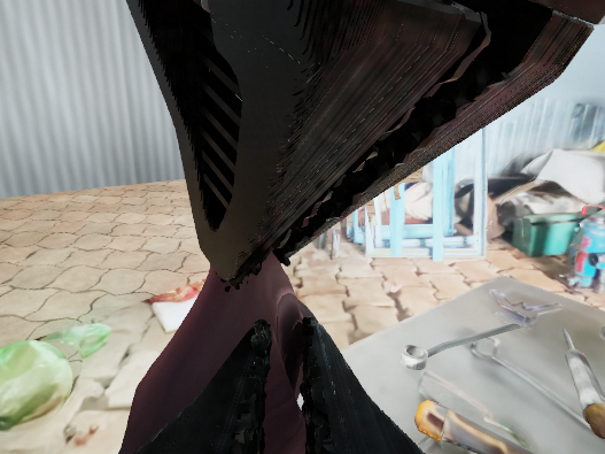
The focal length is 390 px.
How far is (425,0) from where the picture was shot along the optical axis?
34mm

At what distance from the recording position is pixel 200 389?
0.298 ft

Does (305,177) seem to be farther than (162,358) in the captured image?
No

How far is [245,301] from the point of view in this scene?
0.313 ft

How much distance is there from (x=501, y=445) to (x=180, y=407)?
0.32 m

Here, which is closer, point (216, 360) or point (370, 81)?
point (370, 81)

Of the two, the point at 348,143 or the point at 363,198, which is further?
the point at 363,198

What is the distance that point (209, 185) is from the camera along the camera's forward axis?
8.5 cm

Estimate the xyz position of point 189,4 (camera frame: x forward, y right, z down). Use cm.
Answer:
(7.2, -2.1, -4.1)

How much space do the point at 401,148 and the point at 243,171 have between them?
26 millimetres

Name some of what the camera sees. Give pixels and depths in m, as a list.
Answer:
- orange tipped screwdriver (480, 438): 0.324 m
- small silver spanner (419, 355): 0.452 m

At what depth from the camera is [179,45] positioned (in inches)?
2.90

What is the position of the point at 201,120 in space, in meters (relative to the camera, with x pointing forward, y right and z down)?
(0.081, -0.021, -0.022)

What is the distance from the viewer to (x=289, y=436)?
0.08 m

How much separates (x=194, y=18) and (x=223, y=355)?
2.82 inches

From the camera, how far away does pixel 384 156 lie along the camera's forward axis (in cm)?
6.8

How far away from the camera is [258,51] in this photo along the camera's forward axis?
3.9 centimetres
